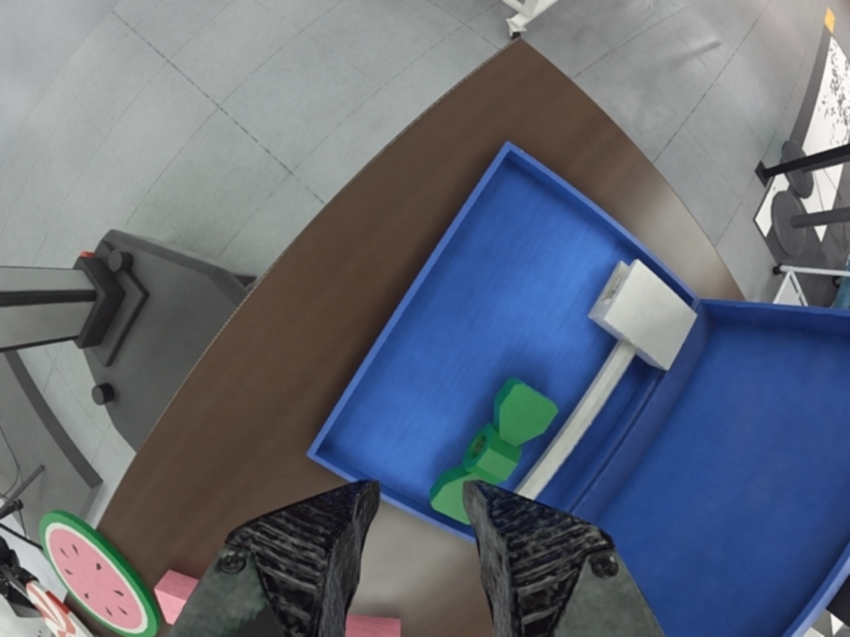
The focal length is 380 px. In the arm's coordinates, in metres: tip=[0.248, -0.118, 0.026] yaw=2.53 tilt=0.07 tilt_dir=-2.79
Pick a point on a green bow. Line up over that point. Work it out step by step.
Green bow: pixel (493, 445)
Going straight down, the gripper lands at: (417, 427)
Gap right in the picture ≈ 0.031 m
Gap up in the picture ≈ -0.002 m
Picture right, in the arm's axes = (cos(yaw), sin(yaw)) = (cos(2.53), sin(2.53)) = (-0.819, 0.574)
Picture up, in the arm's axes = (-sin(yaw), cos(yaw)) = (-0.574, -0.819)
Move = gap right × picture right + gap up × picture up = 0.031 × (-0.819, 0.574) + (-0.002) × (-0.574, -0.819) = (-0.024, 0.019) m
Goal = tip + move = (0.248, -0.118) + (-0.024, 0.019) = (0.224, -0.099) m
Distance to move = √((-0.024)² + 0.019²) = 0.031 m
Lined up before the move (within 0.02 m)? 0.031 ≥ 0.02, so no
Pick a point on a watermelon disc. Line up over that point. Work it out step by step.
Watermelon disc: pixel (97, 590)
Going straight down, the gripper lands at: (417, 427)
Gap right in the picture ≈ -0.263 m
Gap up in the picture ≈ -0.171 m
Picture right, in the arm's axes = (cos(yaw), sin(yaw)) = (cos(2.53), sin(2.53)) = (-0.819, 0.574)
Picture up, in the arm's axes = (-sin(yaw), cos(yaw)) = (-0.574, -0.819)
Move = gap right × picture right + gap up × picture up = -0.263 × (-0.819, 0.574) + (-0.171) × (-0.574, -0.819) = (0.314, -0.011) m
Goal = tip + move = (0.248, -0.118) + (0.314, -0.011) = (0.562, -0.129) m
Distance to move = √(0.314² + (-0.011)²) = 0.314 m
Lined up before the move (within 0.02 m)? 0.314 ≥ 0.02, so no
